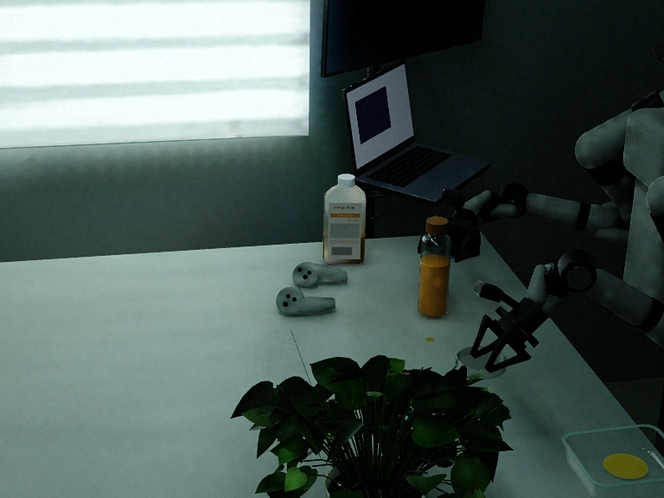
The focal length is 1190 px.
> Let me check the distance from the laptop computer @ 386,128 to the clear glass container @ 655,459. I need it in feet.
4.3
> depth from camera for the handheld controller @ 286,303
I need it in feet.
8.6
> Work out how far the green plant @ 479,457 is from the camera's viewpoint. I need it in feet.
6.0
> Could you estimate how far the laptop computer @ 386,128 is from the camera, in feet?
10.4
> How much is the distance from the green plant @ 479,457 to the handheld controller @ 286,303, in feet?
2.9
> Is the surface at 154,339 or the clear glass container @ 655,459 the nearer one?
clear glass container @ 655,459
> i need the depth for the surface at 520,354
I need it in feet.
6.9
